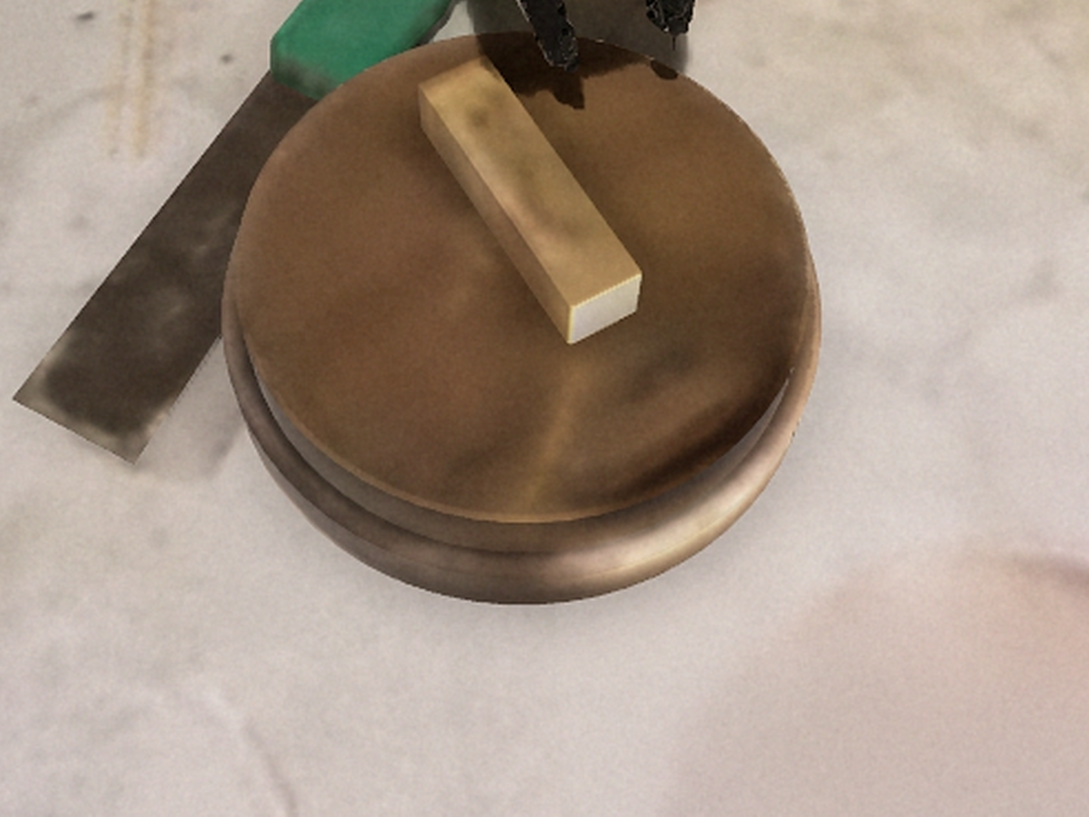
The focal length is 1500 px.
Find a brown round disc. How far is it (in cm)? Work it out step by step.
Location: (585, 266)
Opposite edges: (221, 317), (820, 317)
Size in the image = 820 - 221 = 599 px
Actual size: about 10.9 cm
Depth = focal length * actual size / size in the image = 1500 * 10.9 / 599 = 27.3 cm
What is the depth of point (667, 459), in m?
0.263
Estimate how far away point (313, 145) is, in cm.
29.0
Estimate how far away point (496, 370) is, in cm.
26.9
